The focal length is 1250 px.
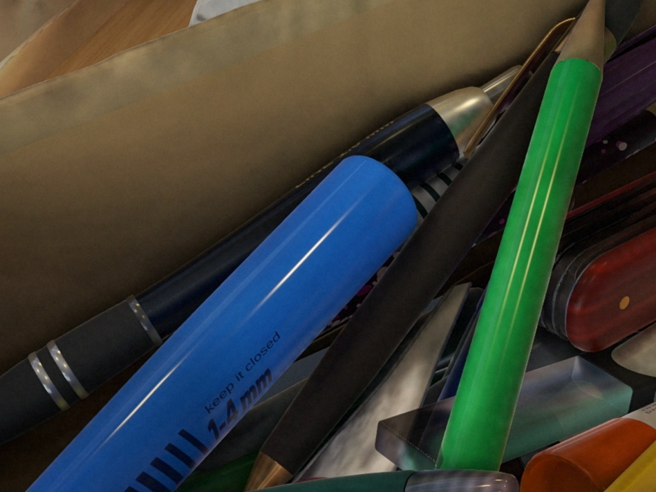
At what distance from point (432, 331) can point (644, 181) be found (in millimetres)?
52

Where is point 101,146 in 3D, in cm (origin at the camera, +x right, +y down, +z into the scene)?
(-4.1, -1.8, 22.5)

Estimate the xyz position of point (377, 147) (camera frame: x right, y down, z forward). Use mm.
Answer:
(9, -19, 239)

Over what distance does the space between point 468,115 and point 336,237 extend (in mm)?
46

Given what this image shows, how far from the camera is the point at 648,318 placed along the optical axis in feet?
0.763

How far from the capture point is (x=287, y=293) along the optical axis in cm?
20.4

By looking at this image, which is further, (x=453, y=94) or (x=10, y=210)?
(x=453, y=94)

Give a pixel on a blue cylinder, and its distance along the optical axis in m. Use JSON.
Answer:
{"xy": [167, 443], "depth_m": 0.187}

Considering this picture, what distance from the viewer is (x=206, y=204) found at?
239 millimetres

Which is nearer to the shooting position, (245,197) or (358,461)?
(358,461)

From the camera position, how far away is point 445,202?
0.231 metres

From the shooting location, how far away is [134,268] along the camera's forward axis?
0.239 m

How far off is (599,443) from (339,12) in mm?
91

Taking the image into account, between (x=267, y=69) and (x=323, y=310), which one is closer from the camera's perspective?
(x=323, y=310)

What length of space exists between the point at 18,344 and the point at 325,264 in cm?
6.6

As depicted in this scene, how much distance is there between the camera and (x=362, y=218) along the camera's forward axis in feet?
0.705

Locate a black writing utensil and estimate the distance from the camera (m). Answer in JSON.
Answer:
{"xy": [485, 182], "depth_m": 0.230}

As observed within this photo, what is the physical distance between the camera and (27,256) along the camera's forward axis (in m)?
0.229

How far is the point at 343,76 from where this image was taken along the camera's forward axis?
240mm
